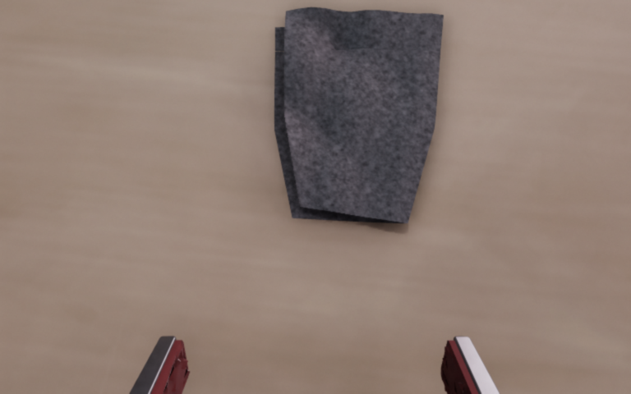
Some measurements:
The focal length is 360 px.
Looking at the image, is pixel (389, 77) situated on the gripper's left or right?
right
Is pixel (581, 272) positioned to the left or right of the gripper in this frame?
right
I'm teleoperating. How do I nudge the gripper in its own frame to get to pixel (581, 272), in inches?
5.6 inches to the right, 0.6 inches down and 2.7 inches forward
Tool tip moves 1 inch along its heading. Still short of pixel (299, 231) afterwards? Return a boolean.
true
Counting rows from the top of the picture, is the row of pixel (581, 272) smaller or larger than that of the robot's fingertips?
smaller
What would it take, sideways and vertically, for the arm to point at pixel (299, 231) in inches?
0.3 inches to the left and 0.1 inches up
